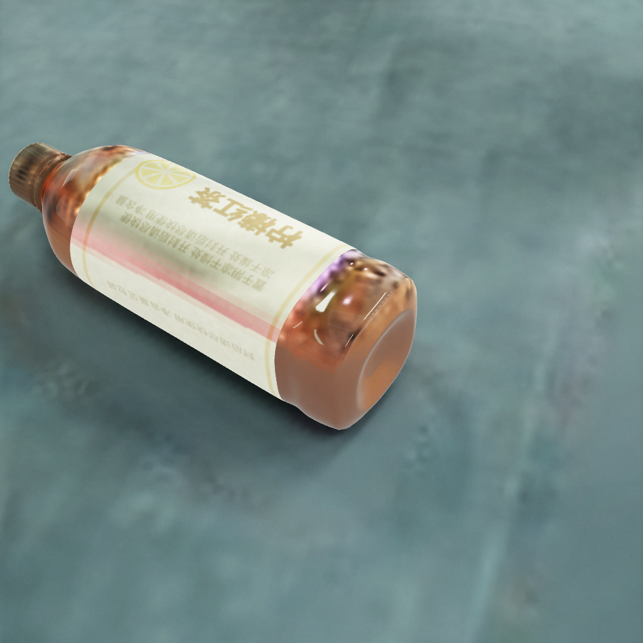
Of the surface at (81, 156) and the brown bottle located at (276, 336), the more remote from the camera is the surface at (81, 156).
From the look of it, the surface at (370, 144) is 18.7 inches from the camera.
The surface at (533, 60) lies at roughly 20.1 inches from the camera.
From where the picture was taken, the surface at (9, 88) is about 20.3 inches away.
